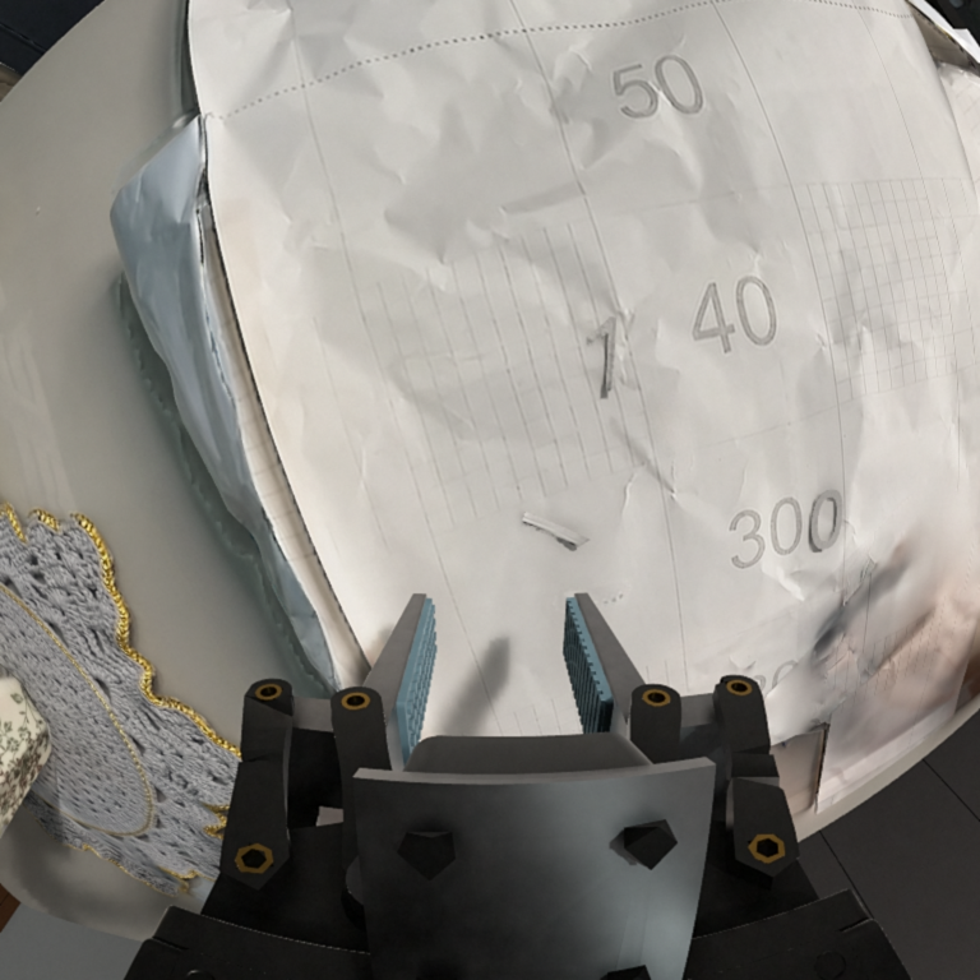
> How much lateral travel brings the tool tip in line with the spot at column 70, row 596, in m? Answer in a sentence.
Centering the tool tip on the spot at column 70, row 596 calls for a sideways translation of 0.258 m to the left.
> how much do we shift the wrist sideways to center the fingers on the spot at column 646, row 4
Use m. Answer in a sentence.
The TCP must translate sideways to align with the spot at column 646, row 4, by 0.070 m to the right.
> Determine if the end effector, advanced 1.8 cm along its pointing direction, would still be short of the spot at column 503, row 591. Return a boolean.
True
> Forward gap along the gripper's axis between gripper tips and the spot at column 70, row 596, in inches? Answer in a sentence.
Along where the gripper points, the separation between its tips and the spot at column 70, row 596 is 1.9 in.
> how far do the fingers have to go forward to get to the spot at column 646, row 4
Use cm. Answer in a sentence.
The approach-axis offset between the TCP and the spot at column 646, row 4 is 3.6 cm.
